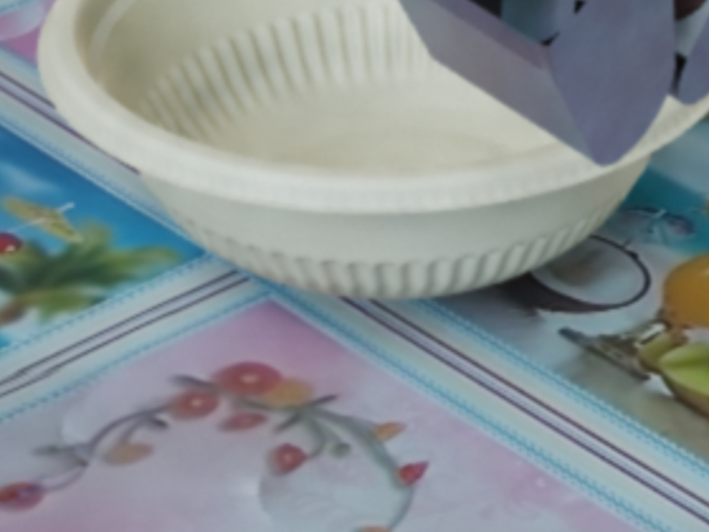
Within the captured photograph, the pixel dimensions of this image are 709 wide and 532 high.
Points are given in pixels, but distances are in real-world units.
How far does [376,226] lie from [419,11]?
6.72 inches

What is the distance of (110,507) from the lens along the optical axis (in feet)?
2.17

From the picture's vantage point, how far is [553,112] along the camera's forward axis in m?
0.52

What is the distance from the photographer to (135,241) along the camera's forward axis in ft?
2.45

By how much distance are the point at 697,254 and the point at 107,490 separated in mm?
145

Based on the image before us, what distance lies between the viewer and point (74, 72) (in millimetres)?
706

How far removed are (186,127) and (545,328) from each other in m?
0.10

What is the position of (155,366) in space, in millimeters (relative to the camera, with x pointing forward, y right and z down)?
(704, -41, 20)

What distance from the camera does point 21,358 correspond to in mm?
708

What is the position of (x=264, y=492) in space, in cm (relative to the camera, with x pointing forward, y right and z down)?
(66.5, -1.7, 4.4)

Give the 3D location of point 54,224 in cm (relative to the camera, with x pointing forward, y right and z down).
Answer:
(75.3, -6.6, -0.9)

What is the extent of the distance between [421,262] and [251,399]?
0.144 ft

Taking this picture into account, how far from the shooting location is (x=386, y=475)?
2.193 feet

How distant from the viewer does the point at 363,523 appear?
2.150ft

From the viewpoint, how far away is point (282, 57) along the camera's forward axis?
0.78m

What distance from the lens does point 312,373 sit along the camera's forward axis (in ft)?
2.29
